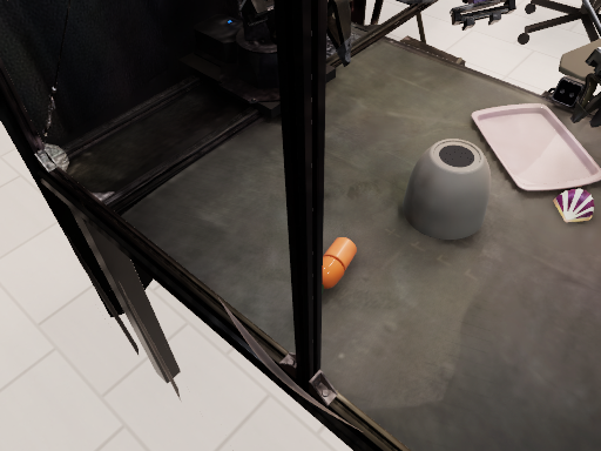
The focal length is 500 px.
What's the distance from my viewpoint to the tray at <514, 136> (millimetres)? Format: JSON
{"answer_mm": 891}
What's the distance from my viewpoint to point <430, 358> (millimetres)? Format: JSON
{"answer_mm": 612}
What's the distance from my viewpoint to the grey pot at <459, 169> (millimetres)? Format: JSON
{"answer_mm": 678}
What's the distance from my viewpoint to point <581, 60> (millimetres)? Format: JSON
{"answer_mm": 1245}
What's the distance from my viewpoint to point <452, 155> (millimetres)? Format: JSON
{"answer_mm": 698}
What's the distance from my viewpoint to point <274, 228> (millimetres)? Format: JSON
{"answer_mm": 762}
Tell me if point <46, 15> is beyond 1000 millimetres from the camera. Format: JSON
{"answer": false}
